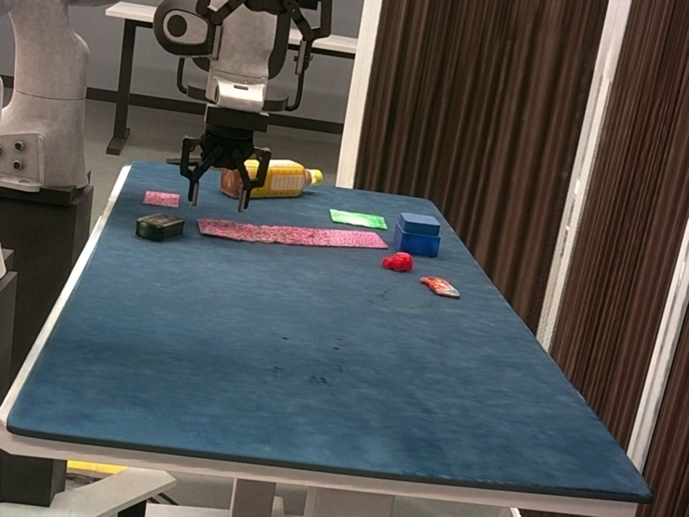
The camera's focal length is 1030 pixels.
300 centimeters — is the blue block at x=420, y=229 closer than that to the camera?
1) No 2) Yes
2) Yes

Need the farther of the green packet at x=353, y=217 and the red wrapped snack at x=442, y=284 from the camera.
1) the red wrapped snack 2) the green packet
2) the green packet

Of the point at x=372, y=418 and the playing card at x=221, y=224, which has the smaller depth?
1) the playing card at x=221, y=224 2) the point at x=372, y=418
2) the point at x=372, y=418

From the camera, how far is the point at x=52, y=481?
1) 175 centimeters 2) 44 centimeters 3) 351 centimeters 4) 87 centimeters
1) 175 centimeters

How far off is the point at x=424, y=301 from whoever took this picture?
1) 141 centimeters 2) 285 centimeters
1) 141 centimeters

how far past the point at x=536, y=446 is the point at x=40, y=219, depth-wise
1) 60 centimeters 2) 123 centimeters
1) 60 centimeters

